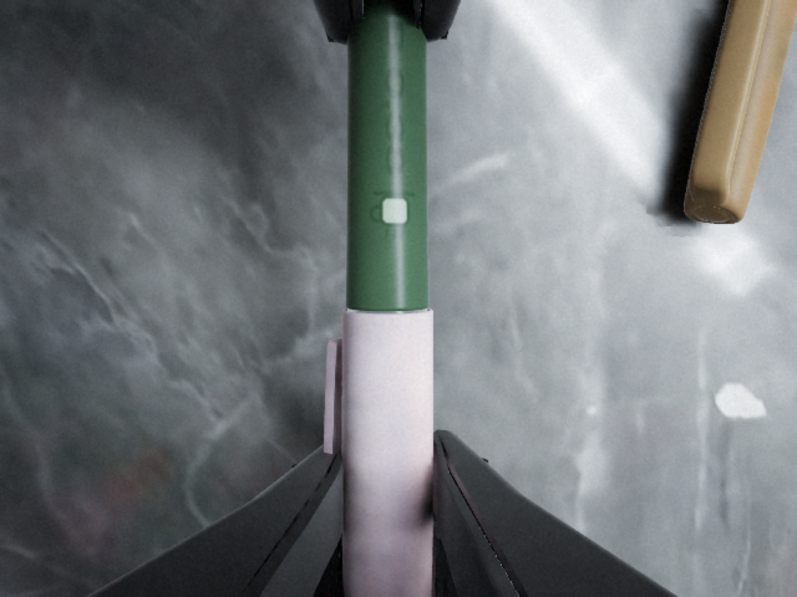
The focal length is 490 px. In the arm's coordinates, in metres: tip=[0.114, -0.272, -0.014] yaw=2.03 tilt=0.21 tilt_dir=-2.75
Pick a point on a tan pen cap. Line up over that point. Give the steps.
Tan pen cap: pixel (757, 55)
Where the gripper would land: (391, 407)
Gap right in the image ≈ 0.075 m
Gap up in the image ≈ 0.080 m
Image right, in the arm's axes = (cos(yaw), sin(yaw)) = (cos(2.03), sin(2.03)) = (-0.443, 0.896)
Image up, in the arm's axes = (-sin(yaw), cos(yaw)) = (-0.896, -0.443)
Move = gap right · image right + gap up · image up = 0.075 · (-0.443, 0.896) + 0.080 · (-0.896, -0.443) = (-0.105, 0.032) m
New position = tip + move = (0.114, -0.272) + (-0.105, 0.032) = (0.009, -0.240) m
Length of the move = √((-0.105)² + 0.032²) = 0.110 m
Lined up before moving (within 0.02 m)? 0.110 ≥ 0.02, so no
